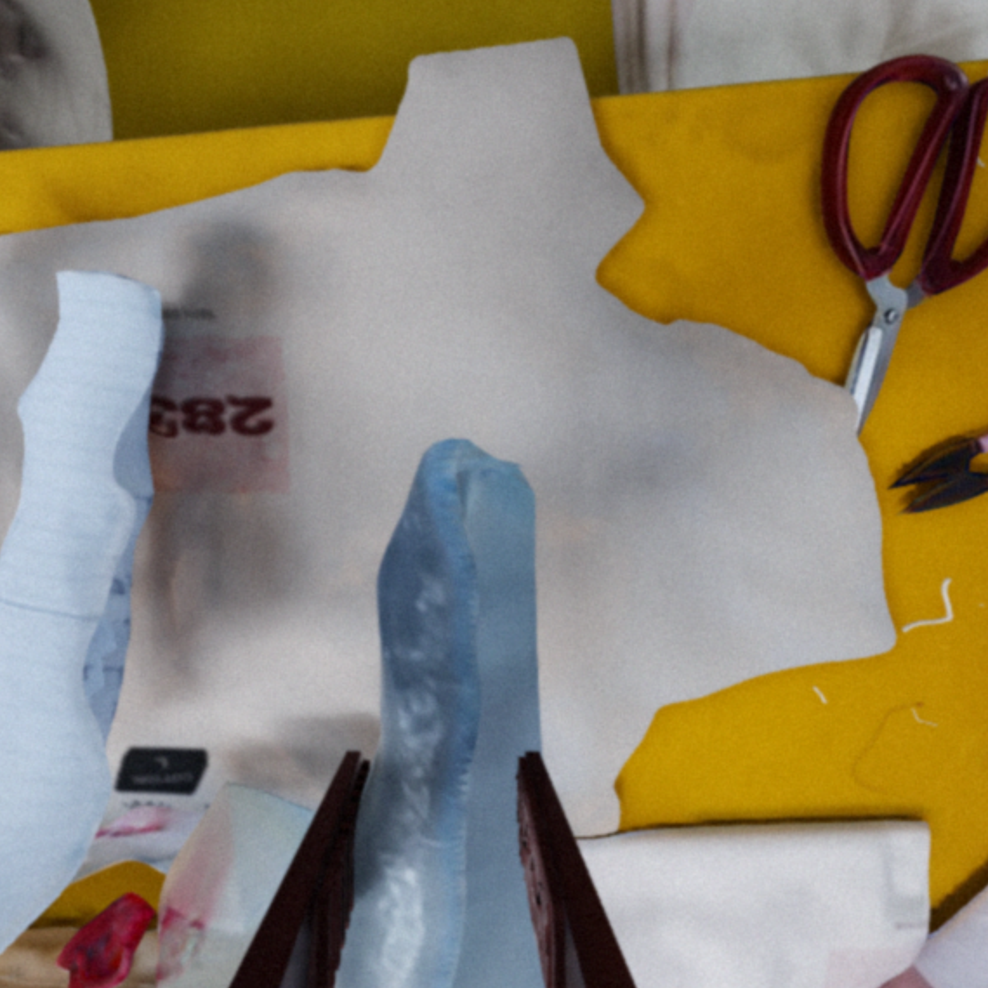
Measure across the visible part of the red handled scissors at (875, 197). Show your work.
True size: about 8.0 cm
Edge pixels: (821, 153), (974, 277)
Apparent size = sqrt((974 - 821)^2 + (277 - 153)^2) = 197 px
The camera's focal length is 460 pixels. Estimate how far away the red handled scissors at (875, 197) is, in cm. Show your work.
Depth = focal length * true size / apparent size = 460 * 8.0 / 197 = 18.7 cm
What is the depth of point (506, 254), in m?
0.189
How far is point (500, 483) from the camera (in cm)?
12.9
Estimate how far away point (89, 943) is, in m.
0.170
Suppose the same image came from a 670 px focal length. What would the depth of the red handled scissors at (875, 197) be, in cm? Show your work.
Depth = focal length * true size / apparent size = 670 * 8.0 / 197 = 27.2 cm
